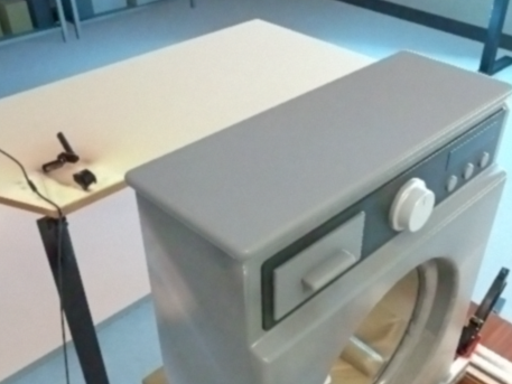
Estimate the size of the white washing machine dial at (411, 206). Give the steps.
Real span: about 4.8 cm
Endpoints: (400, 230), (423, 182)
Apparent span = sqrt((423 - 400)^2 + (230 - 182)^2) = 53 px
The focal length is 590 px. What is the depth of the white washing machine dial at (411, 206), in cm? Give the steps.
Depth = focal length * real span / apparent span = 590 * 4.8 / 53 = 53.4 cm
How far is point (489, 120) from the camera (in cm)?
58.6
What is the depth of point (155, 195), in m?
0.435
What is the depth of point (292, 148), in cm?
49.1
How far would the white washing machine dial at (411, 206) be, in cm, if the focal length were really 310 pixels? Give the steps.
Depth = focal length * real span / apparent span = 310 * 4.8 / 53 = 28.1 cm
